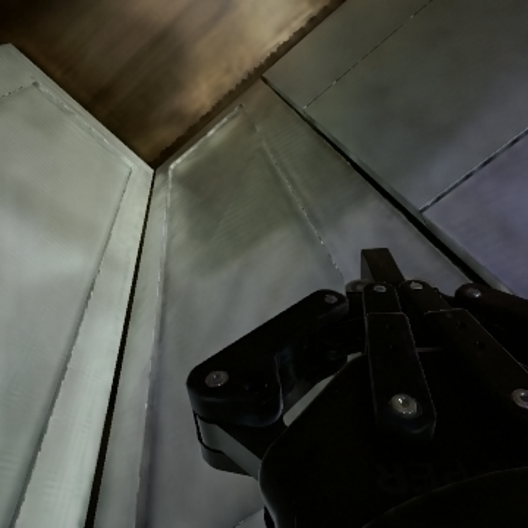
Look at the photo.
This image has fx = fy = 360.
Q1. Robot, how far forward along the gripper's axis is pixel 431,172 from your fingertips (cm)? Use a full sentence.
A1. Projected onto the approach axis, the distance from the fingertips to pixel 431,172 comes to 9.2 cm.

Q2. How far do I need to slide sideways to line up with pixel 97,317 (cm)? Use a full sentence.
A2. The arm's lateral step to align the jaws with pixel 97,317 is 23.8 cm left.

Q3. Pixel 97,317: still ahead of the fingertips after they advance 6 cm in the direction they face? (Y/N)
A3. Y.

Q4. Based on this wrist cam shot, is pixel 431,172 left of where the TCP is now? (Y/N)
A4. N.

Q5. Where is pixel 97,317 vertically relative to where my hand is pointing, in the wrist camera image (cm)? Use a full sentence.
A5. Viewed through the wrist-mounted camera, pixel 97,317 is displaced vertically from the gripper's boresight by 12.2 cm down.

